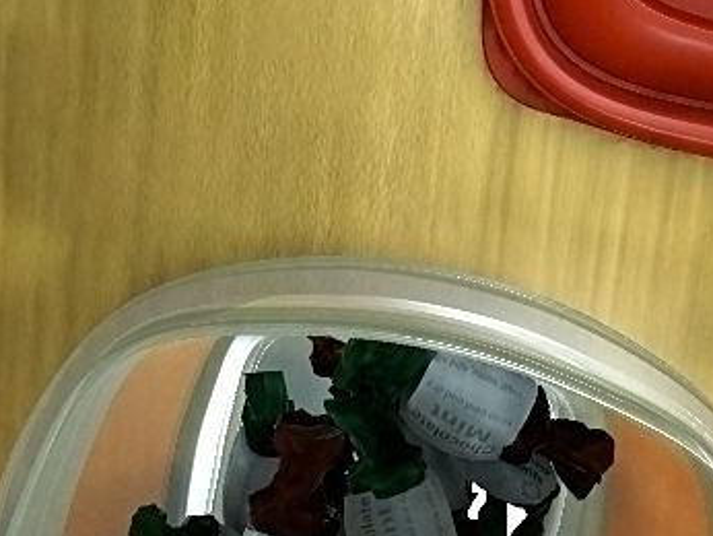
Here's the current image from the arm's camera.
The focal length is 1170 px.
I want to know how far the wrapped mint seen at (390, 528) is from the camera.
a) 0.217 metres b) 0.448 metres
a

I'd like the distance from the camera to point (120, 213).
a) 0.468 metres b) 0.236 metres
b

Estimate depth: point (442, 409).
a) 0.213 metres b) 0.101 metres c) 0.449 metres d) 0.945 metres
a

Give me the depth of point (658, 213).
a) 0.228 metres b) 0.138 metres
a

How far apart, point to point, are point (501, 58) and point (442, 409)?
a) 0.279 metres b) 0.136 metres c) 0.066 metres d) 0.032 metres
c

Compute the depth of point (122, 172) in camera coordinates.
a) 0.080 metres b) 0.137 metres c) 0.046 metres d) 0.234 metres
d

